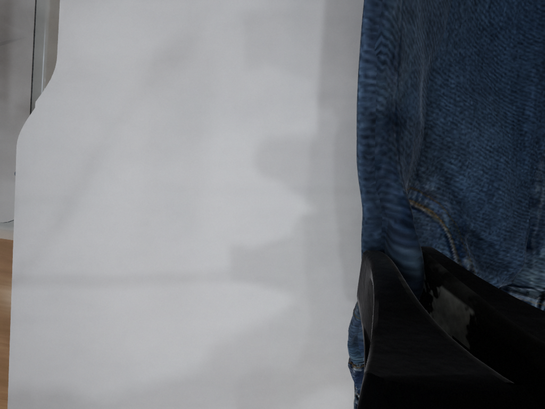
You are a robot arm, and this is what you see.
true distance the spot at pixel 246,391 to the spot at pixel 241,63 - 9 inches.
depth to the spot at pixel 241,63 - 9 inches.
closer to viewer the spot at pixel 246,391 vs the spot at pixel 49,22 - The spot at pixel 246,391.
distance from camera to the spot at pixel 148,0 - 9 inches.
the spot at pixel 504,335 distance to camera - 3 inches.
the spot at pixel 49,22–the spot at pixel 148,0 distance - 17 inches.
